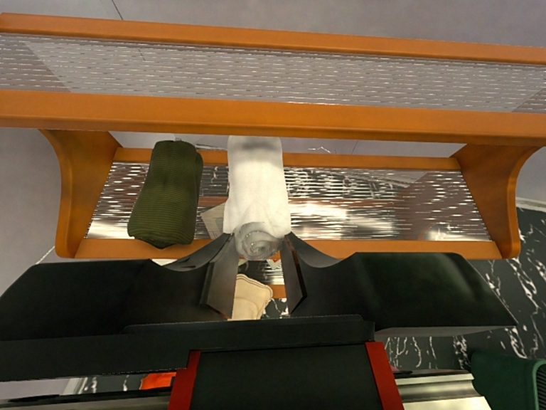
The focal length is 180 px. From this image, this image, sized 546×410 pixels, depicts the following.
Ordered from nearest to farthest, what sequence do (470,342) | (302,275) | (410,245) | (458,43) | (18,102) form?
(302,275), (18,102), (458,43), (410,245), (470,342)

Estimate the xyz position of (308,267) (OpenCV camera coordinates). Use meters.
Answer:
(0.013, 0.023, 0.068)

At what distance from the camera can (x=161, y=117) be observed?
101mm

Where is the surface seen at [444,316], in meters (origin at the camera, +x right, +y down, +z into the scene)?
(0.026, 0.017, 0.028)

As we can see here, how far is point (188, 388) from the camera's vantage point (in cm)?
2.5

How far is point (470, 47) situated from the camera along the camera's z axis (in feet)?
0.489

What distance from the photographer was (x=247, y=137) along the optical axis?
0.462 ft

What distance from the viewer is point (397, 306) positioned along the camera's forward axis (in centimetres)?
2.9

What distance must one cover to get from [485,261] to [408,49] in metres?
0.464

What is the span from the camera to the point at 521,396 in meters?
0.231

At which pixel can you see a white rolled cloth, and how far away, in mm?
[259, 184], 120 mm

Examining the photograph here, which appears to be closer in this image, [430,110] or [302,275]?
[302,275]

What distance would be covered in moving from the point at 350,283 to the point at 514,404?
1.380ft

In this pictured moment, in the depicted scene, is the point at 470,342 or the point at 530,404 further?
the point at 470,342

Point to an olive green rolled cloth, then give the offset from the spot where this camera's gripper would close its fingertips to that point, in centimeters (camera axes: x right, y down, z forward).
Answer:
[159,218], offset (-8.1, -0.2, 0.8)

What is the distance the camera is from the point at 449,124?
0.362ft

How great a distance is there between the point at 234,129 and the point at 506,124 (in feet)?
0.543

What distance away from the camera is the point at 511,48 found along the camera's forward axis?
152mm

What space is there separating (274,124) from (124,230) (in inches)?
8.13
